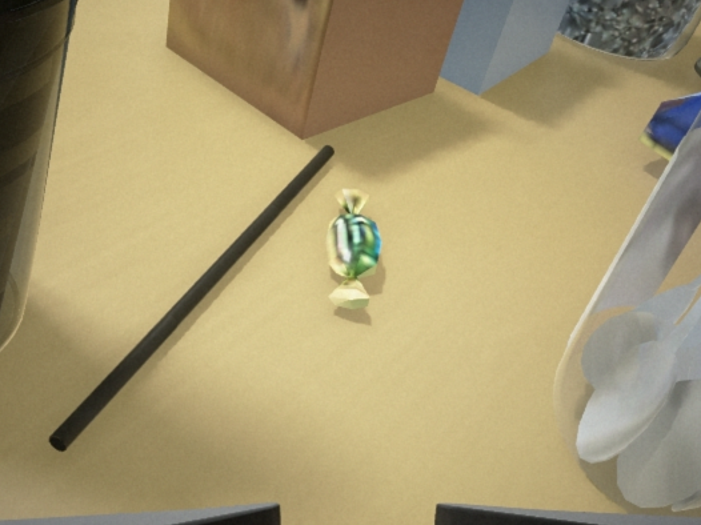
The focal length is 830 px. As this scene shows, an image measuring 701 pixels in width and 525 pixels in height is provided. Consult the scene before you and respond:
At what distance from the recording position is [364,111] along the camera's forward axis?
0.419 metres

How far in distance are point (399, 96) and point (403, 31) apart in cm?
4.1

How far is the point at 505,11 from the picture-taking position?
444 millimetres

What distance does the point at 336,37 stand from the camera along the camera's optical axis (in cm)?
36.6

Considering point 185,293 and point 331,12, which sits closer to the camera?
point 185,293

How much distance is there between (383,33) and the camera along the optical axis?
15.44 inches

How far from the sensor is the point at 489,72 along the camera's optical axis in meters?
0.470

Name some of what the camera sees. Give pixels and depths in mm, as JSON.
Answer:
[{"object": "black straw", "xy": [140, 355], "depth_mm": 256}, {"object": "green wrapped candy", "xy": [352, 260], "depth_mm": 311}]

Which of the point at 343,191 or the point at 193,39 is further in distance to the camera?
the point at 193,39

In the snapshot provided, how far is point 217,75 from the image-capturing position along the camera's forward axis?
412mm

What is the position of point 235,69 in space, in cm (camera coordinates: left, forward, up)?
(5.6, 40.3, 9.3)

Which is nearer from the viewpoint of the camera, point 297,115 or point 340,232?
point 340,232

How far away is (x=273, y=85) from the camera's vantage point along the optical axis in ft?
1.279

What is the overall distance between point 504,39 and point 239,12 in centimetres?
15.4

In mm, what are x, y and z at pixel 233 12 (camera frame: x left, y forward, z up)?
(54, 389, 116)

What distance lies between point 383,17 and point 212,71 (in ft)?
0.295

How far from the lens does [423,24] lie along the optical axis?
0.415 m

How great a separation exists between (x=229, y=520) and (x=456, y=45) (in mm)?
425
